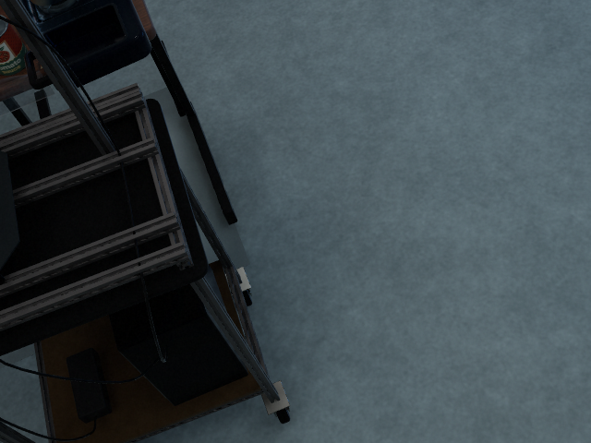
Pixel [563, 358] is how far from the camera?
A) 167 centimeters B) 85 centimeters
A) 167 centimeters
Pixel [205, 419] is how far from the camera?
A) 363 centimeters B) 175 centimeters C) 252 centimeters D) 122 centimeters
B) 175 centimeters
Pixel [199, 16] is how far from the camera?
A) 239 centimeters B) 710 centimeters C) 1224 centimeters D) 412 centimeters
A) 239 centimeters
